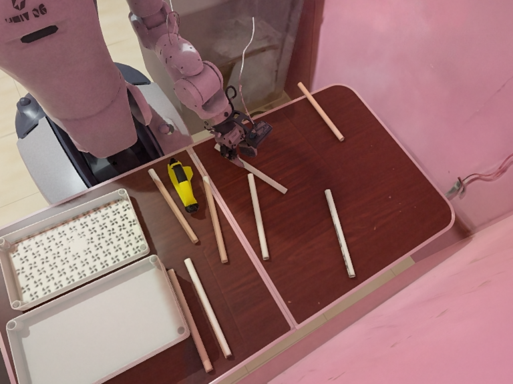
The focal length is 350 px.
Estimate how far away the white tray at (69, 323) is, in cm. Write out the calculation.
Actual span ≈ 18.6 cm
Edge pixels: (75, 290), (113, 373)
Apparent span = √((113 - 75)² + (373 - 290)²) = 91 px
Depth = focal length · actual span / apparent span = 350 · 18.6 / 91 = 71.5 cm
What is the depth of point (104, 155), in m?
1.048
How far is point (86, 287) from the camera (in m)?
0.730
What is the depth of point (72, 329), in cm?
71.2
